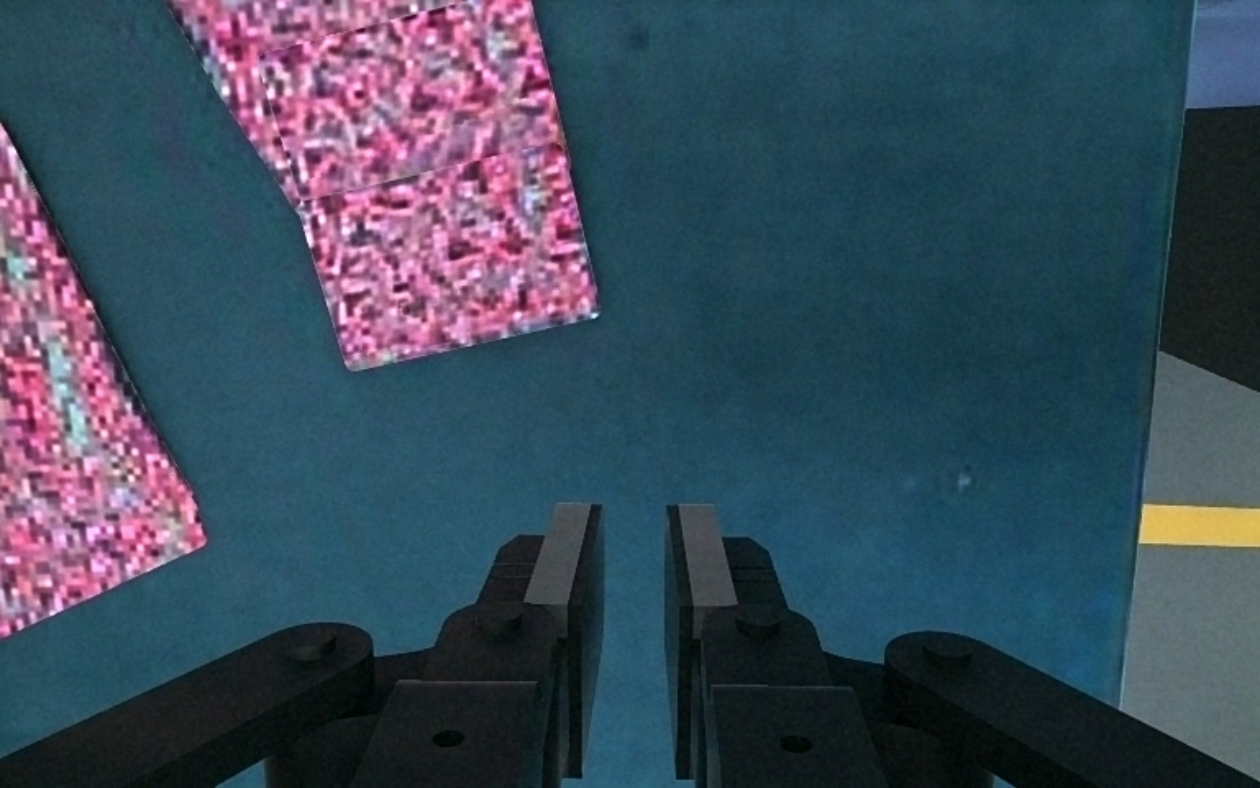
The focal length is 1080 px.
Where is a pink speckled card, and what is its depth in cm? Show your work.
Position in the image: (509, 233)
Edges: (321, 288), (582, 228)
Apparent size = sqrt((582 - 321)^2 + (288 - 228)^2) = 268 px
Actual size ≈ 8.6 cm
Distance = focal length * actual size / apparent size = 1080 * 8.6 / 268 = 34.7 cm
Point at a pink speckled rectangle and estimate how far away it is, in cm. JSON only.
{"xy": [36, 312], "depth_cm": 35.2}
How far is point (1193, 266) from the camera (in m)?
0.605
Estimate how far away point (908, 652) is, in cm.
10.9
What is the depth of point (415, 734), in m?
0.084
